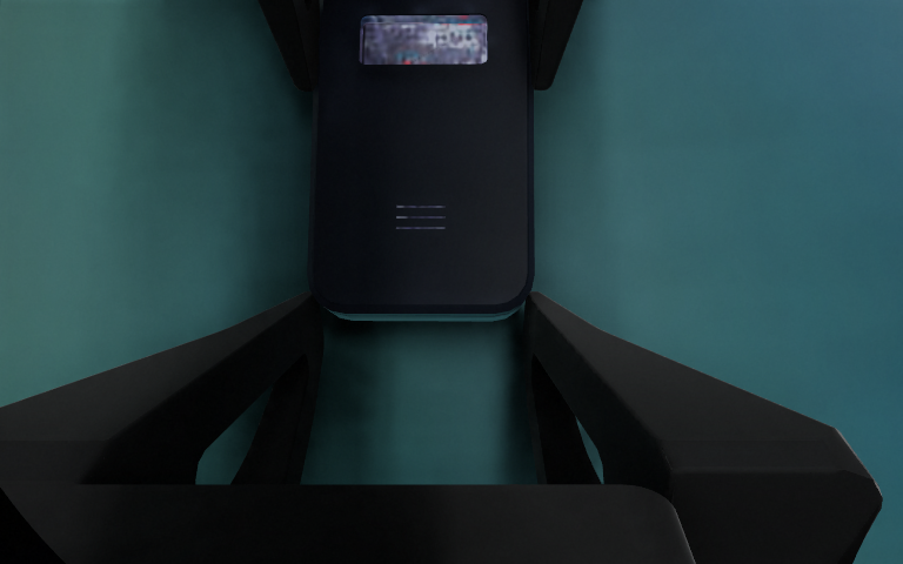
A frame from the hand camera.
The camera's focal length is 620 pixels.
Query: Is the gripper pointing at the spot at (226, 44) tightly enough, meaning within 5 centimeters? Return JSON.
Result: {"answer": false}
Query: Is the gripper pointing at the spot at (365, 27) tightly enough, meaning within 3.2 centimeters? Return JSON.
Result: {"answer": false}
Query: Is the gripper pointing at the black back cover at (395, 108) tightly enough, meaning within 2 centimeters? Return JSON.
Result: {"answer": false}
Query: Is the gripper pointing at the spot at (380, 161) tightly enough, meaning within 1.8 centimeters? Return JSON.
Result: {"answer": false}
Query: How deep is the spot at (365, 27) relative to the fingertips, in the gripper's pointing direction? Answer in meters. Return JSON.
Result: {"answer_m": 0.038}
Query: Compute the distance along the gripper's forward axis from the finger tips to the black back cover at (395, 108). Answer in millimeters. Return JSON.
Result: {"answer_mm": 21}
